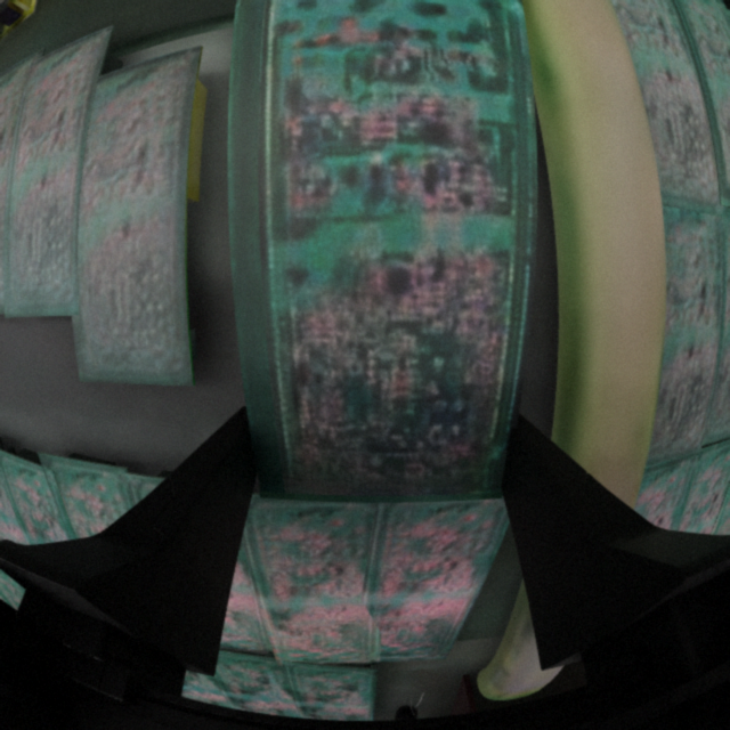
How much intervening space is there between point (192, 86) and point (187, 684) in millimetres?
388

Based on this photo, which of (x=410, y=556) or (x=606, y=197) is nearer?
(x=606, y=197)

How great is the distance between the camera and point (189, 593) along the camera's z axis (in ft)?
0.204

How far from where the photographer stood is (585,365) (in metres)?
0.129

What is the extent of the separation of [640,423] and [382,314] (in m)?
0.127

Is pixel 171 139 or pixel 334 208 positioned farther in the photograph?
pixel 171 139

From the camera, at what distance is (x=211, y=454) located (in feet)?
0.268

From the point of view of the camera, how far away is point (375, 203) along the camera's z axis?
0.247ft

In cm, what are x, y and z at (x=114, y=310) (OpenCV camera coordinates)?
(-10.5, -2.3, 13.3)

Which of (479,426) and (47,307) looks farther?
(47,307)

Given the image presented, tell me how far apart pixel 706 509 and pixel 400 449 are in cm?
24.3

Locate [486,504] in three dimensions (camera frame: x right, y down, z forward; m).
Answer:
(0.055, 0.064, 0.157)

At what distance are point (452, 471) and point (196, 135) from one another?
0.163 m

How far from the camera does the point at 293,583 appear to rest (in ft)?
0.544

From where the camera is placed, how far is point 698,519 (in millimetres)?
166

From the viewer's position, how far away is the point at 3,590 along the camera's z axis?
0.189 meters

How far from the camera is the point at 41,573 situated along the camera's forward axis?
3.4 centimetres
